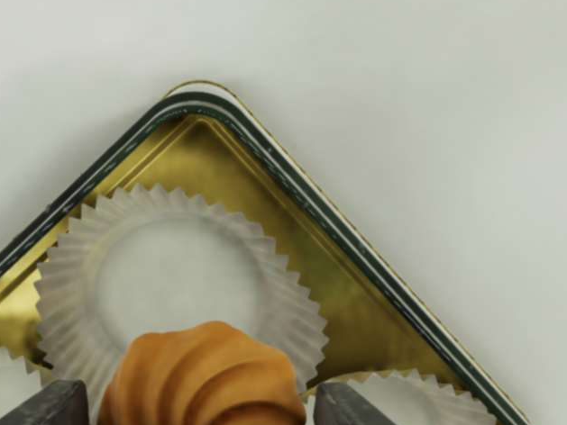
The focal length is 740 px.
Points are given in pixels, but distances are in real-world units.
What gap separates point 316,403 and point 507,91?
0.124 metres

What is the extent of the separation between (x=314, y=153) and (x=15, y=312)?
10.6 cm

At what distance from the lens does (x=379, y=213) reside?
0.757 ft

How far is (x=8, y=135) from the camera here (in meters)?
0.216

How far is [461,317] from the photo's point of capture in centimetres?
24.2

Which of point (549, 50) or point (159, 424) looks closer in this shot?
point (159, 424)

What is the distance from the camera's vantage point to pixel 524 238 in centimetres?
23.6

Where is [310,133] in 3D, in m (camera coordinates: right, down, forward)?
(0.008, -0.024, 0.223)

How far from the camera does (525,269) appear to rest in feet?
0.785

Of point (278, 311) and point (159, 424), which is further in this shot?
point (278, 311)

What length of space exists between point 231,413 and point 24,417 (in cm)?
3.9

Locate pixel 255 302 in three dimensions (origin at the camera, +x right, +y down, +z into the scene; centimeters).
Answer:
(-0.9, 2.9, 23.1)

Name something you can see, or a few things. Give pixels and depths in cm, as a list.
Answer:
- orange cookie (193,397): 13.6 cm

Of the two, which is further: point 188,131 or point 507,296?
point 507,296

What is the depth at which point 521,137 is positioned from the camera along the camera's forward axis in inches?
8.98

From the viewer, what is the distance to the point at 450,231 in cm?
23.4

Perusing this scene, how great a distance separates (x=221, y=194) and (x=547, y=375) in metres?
0.126

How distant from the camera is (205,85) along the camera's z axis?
208mm
